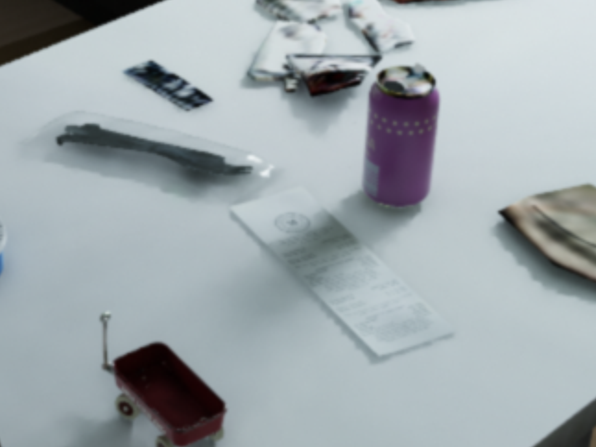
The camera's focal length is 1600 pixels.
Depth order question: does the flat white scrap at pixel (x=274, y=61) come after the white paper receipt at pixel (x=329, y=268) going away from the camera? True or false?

true

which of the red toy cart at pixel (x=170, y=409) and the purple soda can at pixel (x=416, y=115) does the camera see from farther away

the purple soda can

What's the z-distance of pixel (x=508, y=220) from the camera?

147 cm

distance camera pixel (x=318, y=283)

139 cm

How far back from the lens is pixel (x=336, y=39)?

178 cm

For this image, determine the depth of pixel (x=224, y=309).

136 cm

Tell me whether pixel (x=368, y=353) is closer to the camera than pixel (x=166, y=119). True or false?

true

